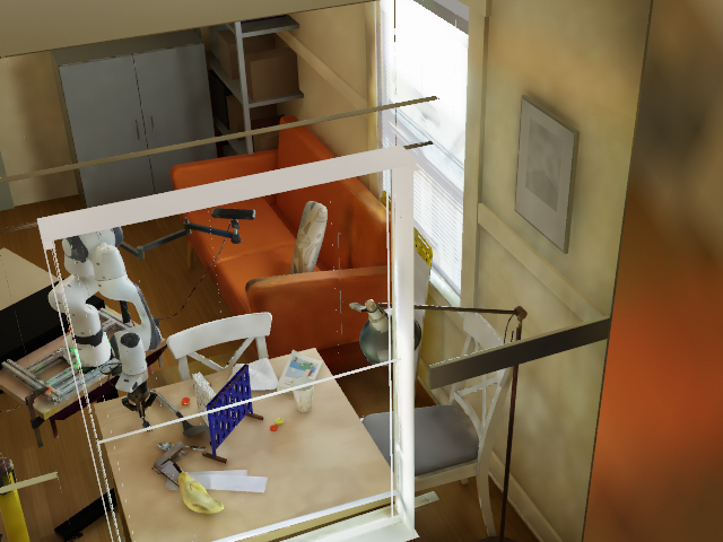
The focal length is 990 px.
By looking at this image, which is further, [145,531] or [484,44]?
[484,44]

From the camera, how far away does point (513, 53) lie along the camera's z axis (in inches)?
136.52

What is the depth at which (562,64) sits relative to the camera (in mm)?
3196

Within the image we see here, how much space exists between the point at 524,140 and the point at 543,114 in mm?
179

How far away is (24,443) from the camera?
472.0 centimetres

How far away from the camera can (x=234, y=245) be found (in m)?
5.400

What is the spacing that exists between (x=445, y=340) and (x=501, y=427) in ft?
1.798

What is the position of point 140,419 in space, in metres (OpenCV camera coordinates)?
(-0.826, 0.556, 3.714)

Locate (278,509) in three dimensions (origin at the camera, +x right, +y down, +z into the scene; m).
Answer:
(-0.277, 0.798, 3.313)

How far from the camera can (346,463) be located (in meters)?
3.496

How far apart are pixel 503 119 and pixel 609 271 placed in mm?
762

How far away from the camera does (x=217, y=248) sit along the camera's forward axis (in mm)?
5377

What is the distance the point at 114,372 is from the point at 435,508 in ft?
5.097

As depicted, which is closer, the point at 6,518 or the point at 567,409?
the point at 6,518

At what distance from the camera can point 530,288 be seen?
3748 millimetres

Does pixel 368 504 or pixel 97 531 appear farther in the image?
pixel 97 531

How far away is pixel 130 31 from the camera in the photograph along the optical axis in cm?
224.7
